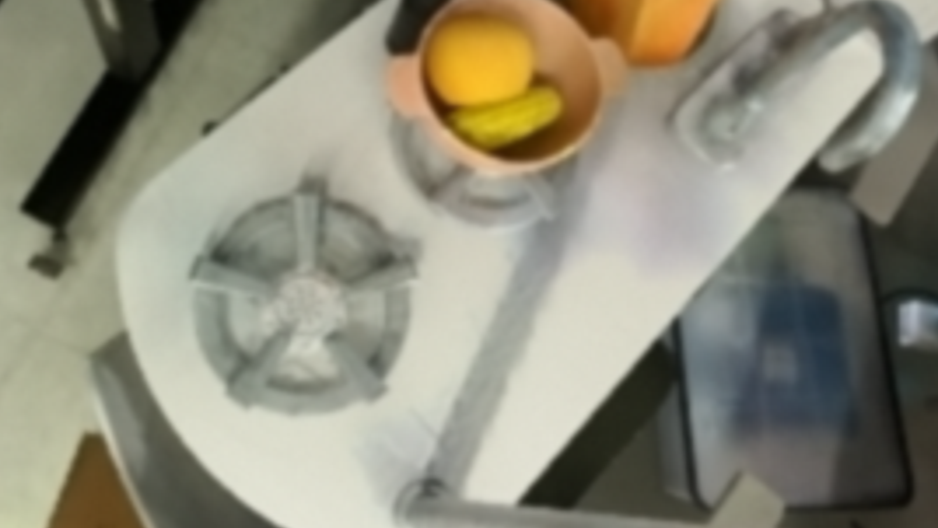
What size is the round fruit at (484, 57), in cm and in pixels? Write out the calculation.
Actual span ≈ 6.6 cm
Edges: (427, 57), (535, 57)
Span in pixels = 535 - 427 = 108 px
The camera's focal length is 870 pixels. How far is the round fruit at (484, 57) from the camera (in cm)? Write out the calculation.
Distance = focal length * actual span / span in pixels = 870 * 6.6 / 108 = 53.2 cm
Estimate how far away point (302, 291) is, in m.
0.530
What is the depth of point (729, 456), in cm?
134.5
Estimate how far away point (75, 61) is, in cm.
147.9
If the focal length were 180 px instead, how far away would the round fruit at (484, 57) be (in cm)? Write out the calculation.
Distance = focal length * actual span / span in pixels = 180 * 6.6 / 108 = 11.0 cm
